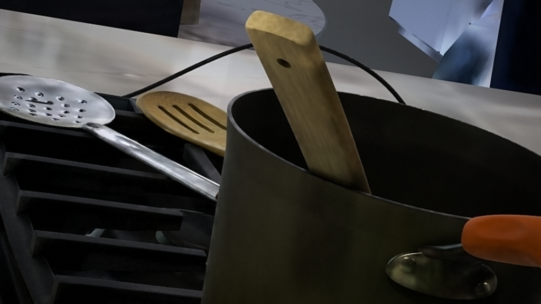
Report the depth value at the wooden utensil at pixel column 294, row 64. Tell me briefly.
Roughly 57.1 cm from the viewpoint.

The thin black cable at pixel column 227, row 51 or the metal skimmer at pixel column 48, row 91: which one is nearer the camera? Tell me briefly.
The metal skimmer.

Estimate the distance from the camera to point column 258, row 123. Tell me briefly.
It's 76.3 cm away.

Point column 386, row 78 is how far from point column 420, row 300? Tell me briefly.
Roughly 85.2 cm in a straight line.

Guess how far point column 510, row 60 is from the lens. Tell me briefly.
Its depth is about 186.3 cm.

How far back is point column 112, row 144 relative to point column 420, row 300, as seen by the camera? Tell me briefly.
About 32.2 cm further away.

dist the metal skimmer at pixel column 48, row 91 to the thin black cable at pixel column 227, row 51? Tell me briefly.
Roughly 22.2 cm.

Is point column 386, row 78 more than 100 cm from where the picture was taken? (Y/N)
Y

